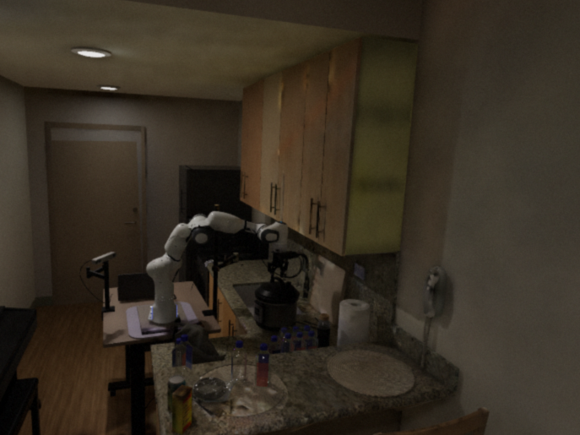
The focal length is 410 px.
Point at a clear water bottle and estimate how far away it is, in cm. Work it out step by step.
Position in the image: (240, 365)
Edges: (238, 348), (238, 384)
Apparent span = 384 - 348 = 36 px
Actual span ≈ 15.4 cm
Distance = focal length · actual span / apparent span = 410 · 15.4 / 36 = 175.4 cm
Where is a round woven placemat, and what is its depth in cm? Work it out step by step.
Position in the image: (373, 379)
Edges: (327, 364), (414, 382)
Apparent span = √((414 - 327)² + (382 - 364)²) = 89 px
Actual span ≈ 37.6 cm
Distance = focal length · actual span / apparent span = 410 · 37.6 / 89 = 173.2 cm
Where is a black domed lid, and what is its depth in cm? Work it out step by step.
Position in the image: (266, 296)
Edges: (255, 290), (297, 290)
Apparent span = 297 - 255 = 42 px
Actual span ≈ 26.1 cm
Distance = focal length · actual span / apparent span = 410 · 26.1 / 42 = 254.8 cm
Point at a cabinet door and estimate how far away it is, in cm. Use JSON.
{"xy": [292, 171], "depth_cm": 259.7}
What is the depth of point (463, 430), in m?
1.408
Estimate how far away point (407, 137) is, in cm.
201.1
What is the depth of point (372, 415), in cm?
205.1
